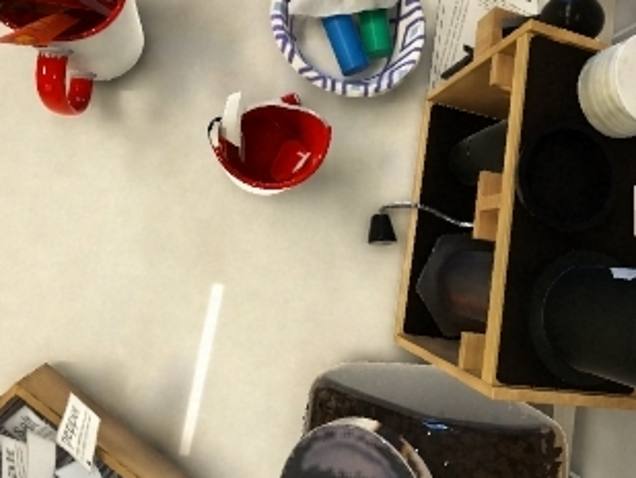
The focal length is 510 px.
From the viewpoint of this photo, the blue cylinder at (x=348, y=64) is 19 inches away.
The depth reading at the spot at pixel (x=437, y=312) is 19 inches.
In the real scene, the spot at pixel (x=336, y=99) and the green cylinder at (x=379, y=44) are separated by 3 inches, point to point.
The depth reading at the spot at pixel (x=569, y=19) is 14 inches.
